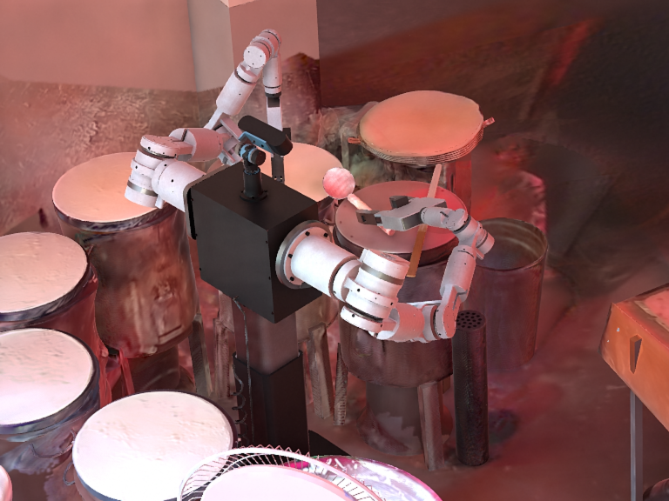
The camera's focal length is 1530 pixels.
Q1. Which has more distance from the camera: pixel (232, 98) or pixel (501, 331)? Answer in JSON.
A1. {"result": "pixel (501, 331)"}

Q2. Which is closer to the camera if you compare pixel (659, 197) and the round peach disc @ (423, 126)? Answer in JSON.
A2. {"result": "round peach disc @ (423, 126)"}

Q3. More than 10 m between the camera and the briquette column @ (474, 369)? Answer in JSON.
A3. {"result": false}

